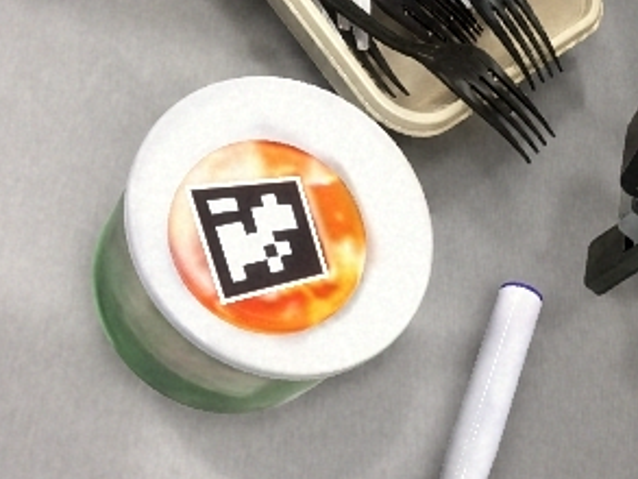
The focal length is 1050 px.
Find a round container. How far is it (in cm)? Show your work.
Location: (305, 236)
Opposite edges: (168, 237), (365, 237)
Size in the image = 365 - 168 = 197 px
Real size ≈ 6.3 cm
Distance from the camera = focal length × real size / size in the image = 1050 × 6.3 / 197 = 33.6 cm
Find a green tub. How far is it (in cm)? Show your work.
Location: (207, 364)
Opposite edges: (100, 319), (408, 161)
Size in the image = √((408 - 100)² + (319 - 161)²) = 346 px
Real size ≈ 11.6 cm
Distance from the camera = focal length × real size / size in the image = 1050 × 11.6 / 346 = 35.2 cm
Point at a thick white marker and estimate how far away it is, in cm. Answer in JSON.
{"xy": [506, 327], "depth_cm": 42.4}
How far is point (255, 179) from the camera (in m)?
0.328
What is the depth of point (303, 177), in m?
0.337
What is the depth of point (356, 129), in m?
0.365
